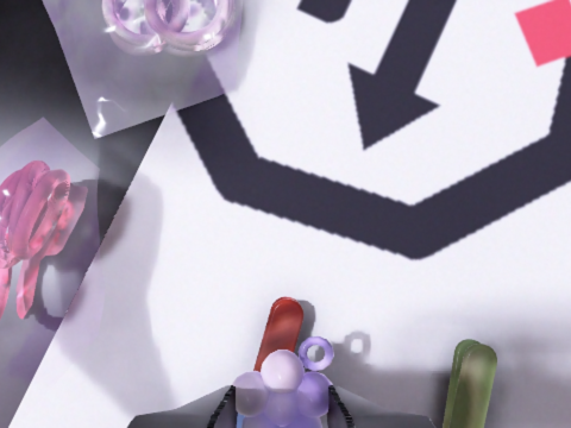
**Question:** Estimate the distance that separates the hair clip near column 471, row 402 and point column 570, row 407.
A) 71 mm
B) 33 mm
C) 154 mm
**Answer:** B

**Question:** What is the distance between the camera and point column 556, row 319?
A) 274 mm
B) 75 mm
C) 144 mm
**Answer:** C

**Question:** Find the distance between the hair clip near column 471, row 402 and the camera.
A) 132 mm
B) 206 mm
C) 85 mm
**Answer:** A

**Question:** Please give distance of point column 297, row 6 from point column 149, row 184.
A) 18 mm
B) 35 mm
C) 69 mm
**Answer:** C

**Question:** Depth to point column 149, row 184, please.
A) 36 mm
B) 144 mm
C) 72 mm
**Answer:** B

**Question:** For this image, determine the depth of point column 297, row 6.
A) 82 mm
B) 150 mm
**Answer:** B

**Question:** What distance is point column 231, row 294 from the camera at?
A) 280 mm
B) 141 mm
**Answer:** B

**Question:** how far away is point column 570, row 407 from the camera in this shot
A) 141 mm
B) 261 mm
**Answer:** A

